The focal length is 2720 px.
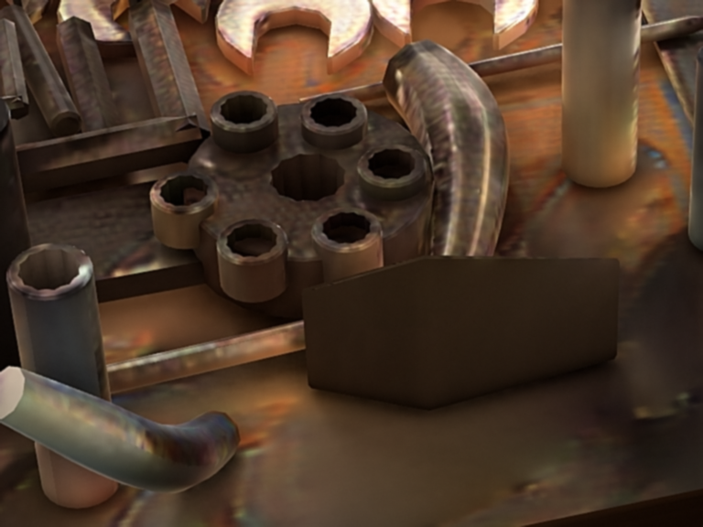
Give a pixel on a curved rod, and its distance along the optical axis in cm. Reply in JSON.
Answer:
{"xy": [70, 426], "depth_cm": 52.3}

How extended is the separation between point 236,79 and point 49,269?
14.8 cm

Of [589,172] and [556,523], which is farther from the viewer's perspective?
[589,172]

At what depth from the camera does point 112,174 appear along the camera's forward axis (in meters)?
0.642

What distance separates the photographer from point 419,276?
1.859 ft

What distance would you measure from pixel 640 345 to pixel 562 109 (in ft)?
0.218

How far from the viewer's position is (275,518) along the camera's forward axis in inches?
22.45

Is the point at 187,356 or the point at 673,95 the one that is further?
the point at 673,95

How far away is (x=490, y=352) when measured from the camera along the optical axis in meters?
0.587

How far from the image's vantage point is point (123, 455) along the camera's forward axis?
0.534 metres

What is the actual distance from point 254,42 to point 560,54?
0.078 metres

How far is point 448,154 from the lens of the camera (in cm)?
62.9

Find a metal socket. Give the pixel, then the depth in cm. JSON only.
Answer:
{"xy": [598, 43], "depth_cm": 61.9}

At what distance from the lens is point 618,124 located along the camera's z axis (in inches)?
25.00

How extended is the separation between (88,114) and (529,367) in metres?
0.137

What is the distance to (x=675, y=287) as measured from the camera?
0.619 m

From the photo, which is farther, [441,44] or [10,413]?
[441,44]

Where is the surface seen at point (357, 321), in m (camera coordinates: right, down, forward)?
(0.001, 0.012, 0.581)

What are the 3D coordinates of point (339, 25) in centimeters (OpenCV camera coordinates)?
(-0.3, -6.1, 69.1)

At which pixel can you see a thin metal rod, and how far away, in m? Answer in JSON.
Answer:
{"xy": [481, 67], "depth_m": 0.675}
